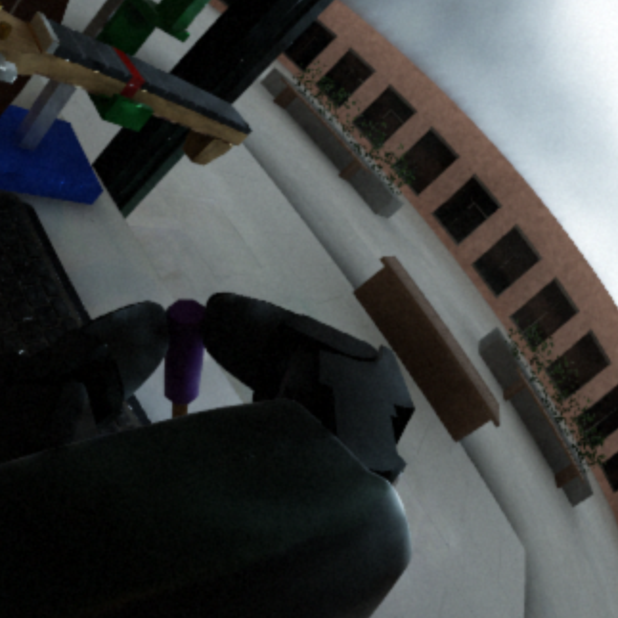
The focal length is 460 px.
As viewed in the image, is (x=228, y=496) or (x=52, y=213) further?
(x=52, y=213)

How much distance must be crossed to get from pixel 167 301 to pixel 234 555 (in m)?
0.44

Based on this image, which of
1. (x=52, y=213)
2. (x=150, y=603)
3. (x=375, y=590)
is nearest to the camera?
(x=150, y=603)

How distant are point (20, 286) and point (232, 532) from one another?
0.32 metres

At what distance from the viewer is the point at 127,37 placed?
0.14m

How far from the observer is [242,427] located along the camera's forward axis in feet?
0.22

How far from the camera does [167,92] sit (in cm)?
14.7

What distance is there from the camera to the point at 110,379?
11.7cm

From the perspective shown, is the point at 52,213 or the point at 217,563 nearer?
the point at 217,563

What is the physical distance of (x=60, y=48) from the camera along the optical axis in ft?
0.34

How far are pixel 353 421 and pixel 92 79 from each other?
0.12 meters

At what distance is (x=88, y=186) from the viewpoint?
1.382 ft

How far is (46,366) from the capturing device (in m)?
0.10

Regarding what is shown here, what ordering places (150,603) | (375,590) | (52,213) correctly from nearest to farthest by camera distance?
(150,603)
(375,590)
(52,213)

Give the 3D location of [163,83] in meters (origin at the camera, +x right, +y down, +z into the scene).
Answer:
(-0.052, -0.083, 0.149)

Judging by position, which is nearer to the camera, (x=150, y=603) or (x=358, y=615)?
(x=150, y=603)

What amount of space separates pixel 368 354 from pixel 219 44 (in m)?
0.47

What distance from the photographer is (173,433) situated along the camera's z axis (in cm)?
6.2

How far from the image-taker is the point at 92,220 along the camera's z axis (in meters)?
0.43

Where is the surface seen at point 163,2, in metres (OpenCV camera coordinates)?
(-0.044, -0.099, 0.120)

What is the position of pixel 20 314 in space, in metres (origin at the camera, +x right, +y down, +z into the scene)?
(-0.201, 0.011, 0.279)

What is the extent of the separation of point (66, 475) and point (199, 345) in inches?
3.83

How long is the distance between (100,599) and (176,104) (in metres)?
0.16
